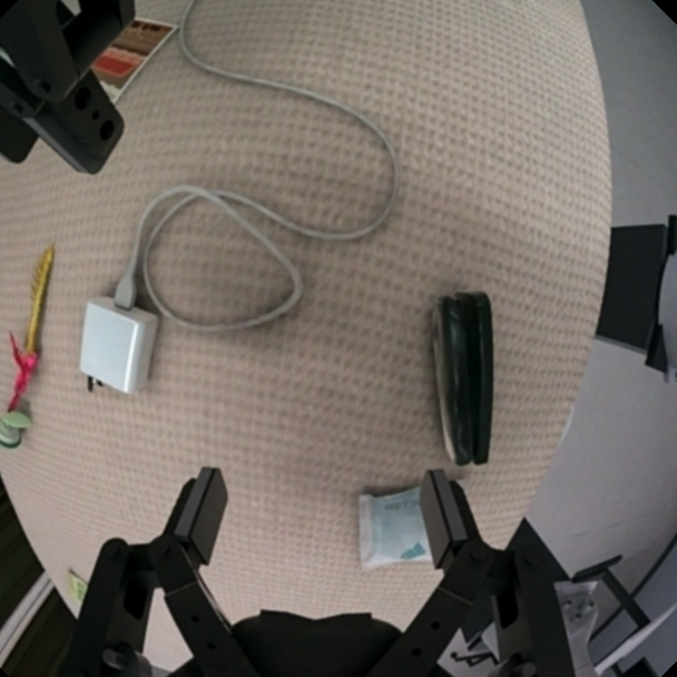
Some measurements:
The cable plug at (125, 298) and the spot at (463, 241): distance? A rough figure will do.
23 cm.
The colourful toy at (8, 434) and the white power adapter at (105, 345): distance? A rough figure will do.
19 cm.
The spot at (543, 43) and the charging cable at (227, 208): distance? A rough figure will do.
32 cm.
